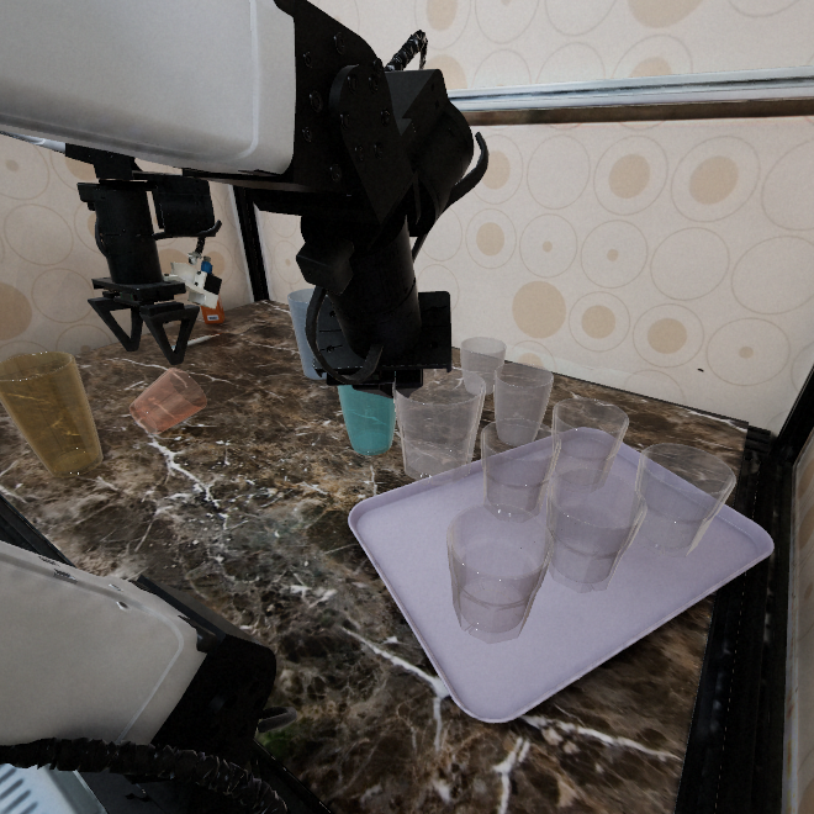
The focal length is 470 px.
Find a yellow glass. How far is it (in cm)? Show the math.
Location: (48, 428)
Opposite edges: (25, 355), (66, 477)
Apparent size = √((66 - 25)² + (477 - 355)²) = 129 px
Physical size ≈ 15.2 cm
Distance = focal length × physical size / apparent size = 470 × 15.2 / 129 = 55.4 cm
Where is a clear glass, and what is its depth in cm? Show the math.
Location: (444, 411)
Opposite edges: (399, 429), (479, 423)
Apparent size = √((479 - 399)² + (429 - 423)²) = 80 px
Physical size ≈ 7.1 cm
Distance = focal length × physical size / apparent size = 470 × 7.1 / 80 = 41.7 cm
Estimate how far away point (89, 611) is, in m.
0.167
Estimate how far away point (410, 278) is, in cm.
28.1
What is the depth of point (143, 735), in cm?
19.2
